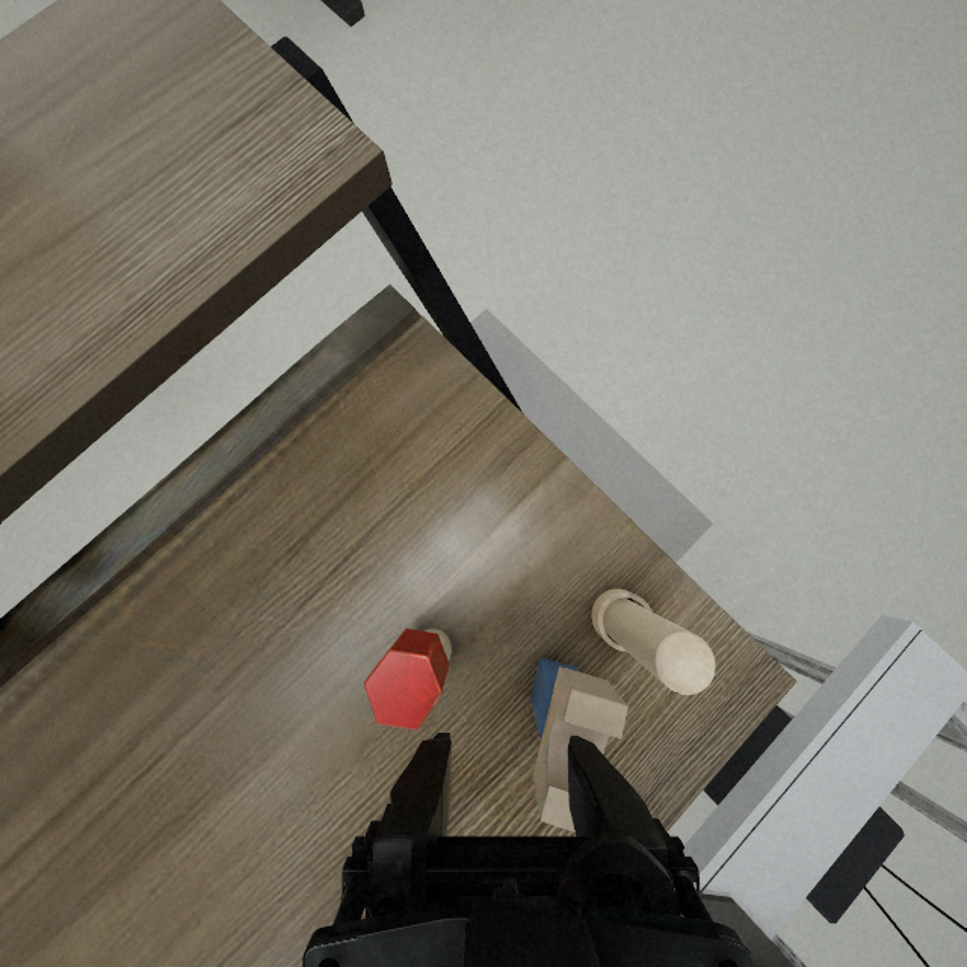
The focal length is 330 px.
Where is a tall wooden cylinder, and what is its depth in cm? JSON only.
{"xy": [691, 662], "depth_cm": 16.4}
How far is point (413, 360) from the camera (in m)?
0.280
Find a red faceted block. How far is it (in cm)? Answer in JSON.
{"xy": [392, 689], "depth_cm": 18.2}
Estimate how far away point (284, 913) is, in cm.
22.9
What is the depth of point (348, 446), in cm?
27.1
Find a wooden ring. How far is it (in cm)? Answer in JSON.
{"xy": [599, 611], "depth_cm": 23.9}
